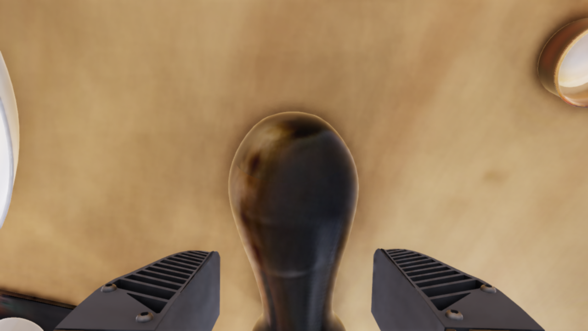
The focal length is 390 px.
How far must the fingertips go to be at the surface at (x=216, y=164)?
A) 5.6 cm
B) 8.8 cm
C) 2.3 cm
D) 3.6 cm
A) 5.6 cm
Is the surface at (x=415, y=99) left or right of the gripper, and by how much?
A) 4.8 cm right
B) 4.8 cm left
A) 4.8 cm right
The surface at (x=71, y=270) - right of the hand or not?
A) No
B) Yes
A) No
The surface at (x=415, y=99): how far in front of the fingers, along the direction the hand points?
0.9 cm
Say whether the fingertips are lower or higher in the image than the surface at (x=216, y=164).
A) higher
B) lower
B) lower
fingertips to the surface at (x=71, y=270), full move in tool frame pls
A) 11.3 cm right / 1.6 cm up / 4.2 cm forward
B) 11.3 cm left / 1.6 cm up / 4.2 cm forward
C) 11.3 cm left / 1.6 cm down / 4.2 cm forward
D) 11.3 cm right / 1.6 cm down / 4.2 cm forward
C) 11.3 cm left / 1.6 cm down / 4.2 cm forward
